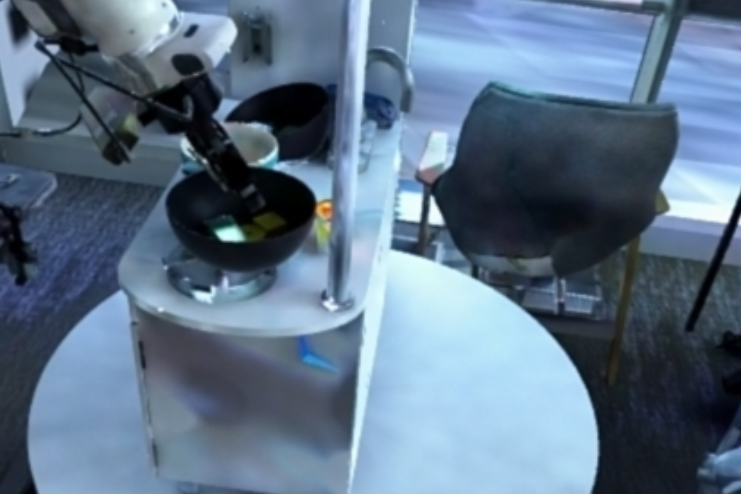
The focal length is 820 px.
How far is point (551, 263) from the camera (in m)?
2.573
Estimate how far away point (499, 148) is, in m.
2.137
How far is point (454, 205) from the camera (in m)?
2.432
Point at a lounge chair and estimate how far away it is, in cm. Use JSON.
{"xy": [549, 209], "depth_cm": 232.6}
